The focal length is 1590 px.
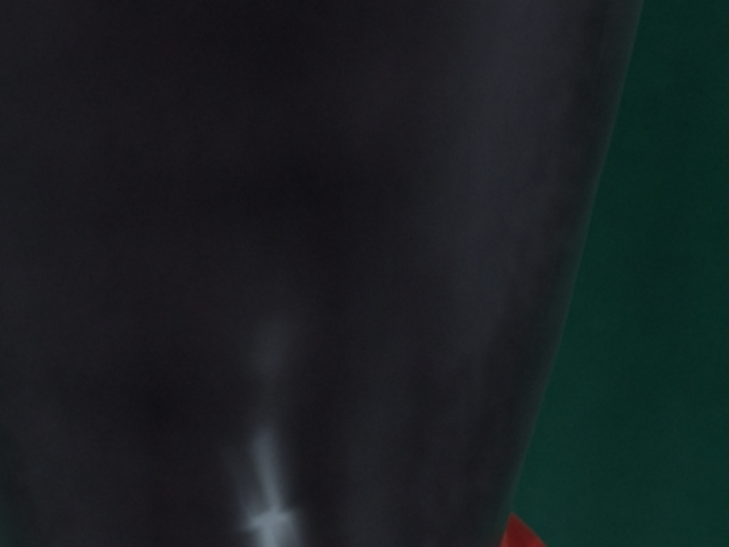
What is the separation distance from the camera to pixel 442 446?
0.159ft

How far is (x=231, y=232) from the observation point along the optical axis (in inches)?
1.57

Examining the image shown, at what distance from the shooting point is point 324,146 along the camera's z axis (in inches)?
1.52

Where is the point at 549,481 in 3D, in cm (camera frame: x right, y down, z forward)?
(1.7, 1.9, 14.7)

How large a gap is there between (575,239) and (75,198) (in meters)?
0.016

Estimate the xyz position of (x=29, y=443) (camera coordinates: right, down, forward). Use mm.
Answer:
(-10, 5, 47)

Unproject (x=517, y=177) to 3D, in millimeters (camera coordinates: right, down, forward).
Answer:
(4, -3, 43)

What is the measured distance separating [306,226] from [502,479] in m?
0.017

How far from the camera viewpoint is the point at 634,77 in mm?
123

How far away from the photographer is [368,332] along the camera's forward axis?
4.3 cm

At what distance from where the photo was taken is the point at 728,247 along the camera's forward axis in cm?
13.3

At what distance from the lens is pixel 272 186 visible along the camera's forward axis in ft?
0.128

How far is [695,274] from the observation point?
0.442 ft

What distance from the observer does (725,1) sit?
0.120 metres
